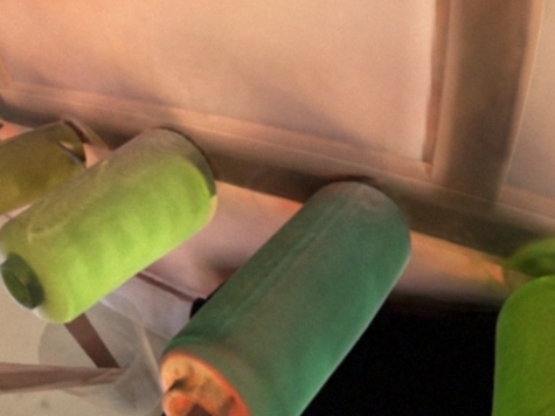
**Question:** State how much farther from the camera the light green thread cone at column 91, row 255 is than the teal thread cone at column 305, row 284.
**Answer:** 40 mm

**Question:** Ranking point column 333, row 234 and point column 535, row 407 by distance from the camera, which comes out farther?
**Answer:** point column 333, row 234

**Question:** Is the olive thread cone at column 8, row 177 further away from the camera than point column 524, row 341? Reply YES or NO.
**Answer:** YES

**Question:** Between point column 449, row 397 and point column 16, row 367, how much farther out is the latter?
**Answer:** 53 mm

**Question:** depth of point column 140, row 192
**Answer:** 212 mm

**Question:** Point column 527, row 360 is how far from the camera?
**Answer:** 131 mm

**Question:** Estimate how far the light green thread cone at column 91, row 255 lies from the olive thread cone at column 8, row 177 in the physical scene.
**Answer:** 111 mm

